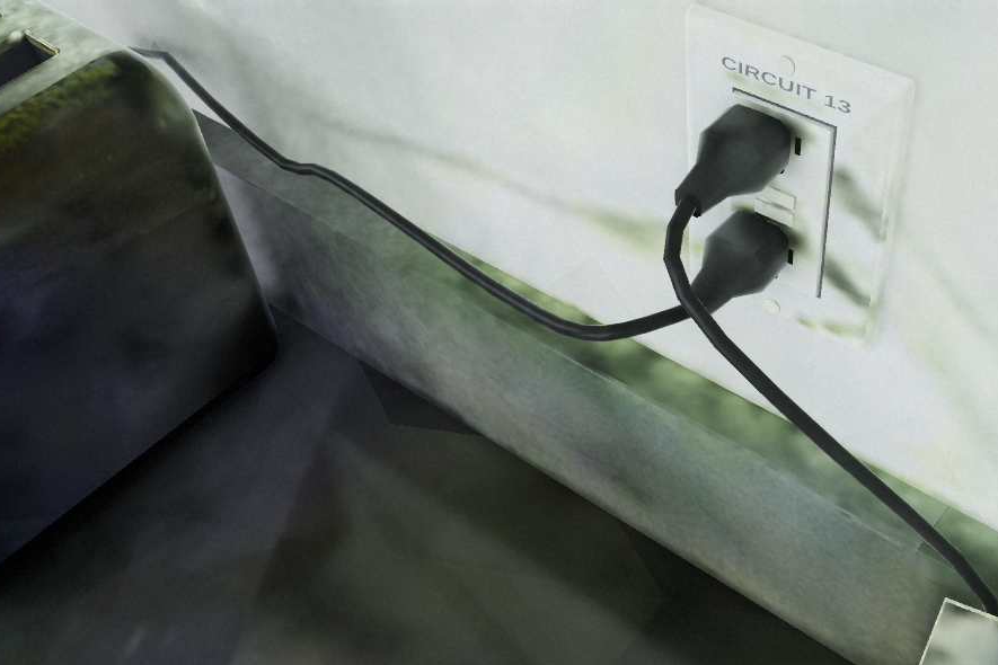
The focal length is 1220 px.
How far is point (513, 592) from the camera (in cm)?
53.3
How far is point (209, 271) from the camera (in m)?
0.566
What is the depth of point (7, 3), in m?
0.541
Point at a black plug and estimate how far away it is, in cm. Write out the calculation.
Location: (734, 254)
Edge pixels: (708, 234), (764, 290)
Apparent size = √((764 - 708)² + (290 - 234)²) = 79 px
Real size ≈ 2.4 cm
Depth = focal length · real size / apparent size = 1220 · 2.4 / 79 = 37.1 cm
